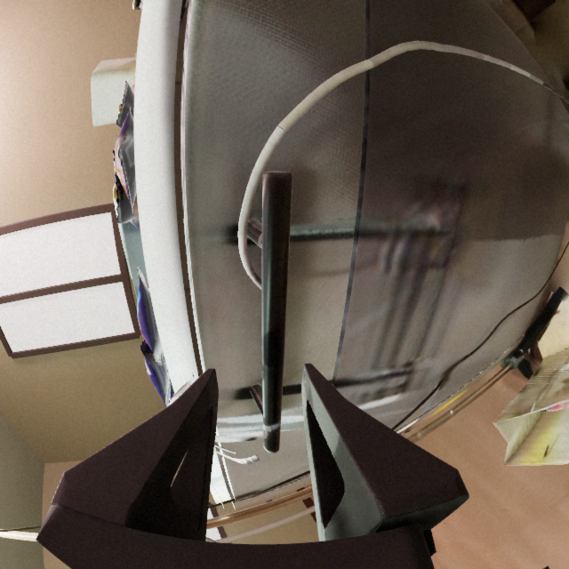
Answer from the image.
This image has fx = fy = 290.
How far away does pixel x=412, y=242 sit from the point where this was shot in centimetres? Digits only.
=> 16.7
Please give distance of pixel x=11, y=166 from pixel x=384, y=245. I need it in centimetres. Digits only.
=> 195.9
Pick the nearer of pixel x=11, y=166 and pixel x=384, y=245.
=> pixel x=384, y=245
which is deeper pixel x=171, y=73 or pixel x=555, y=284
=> pixel x=555, y=284
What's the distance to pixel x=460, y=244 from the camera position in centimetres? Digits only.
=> 19.5
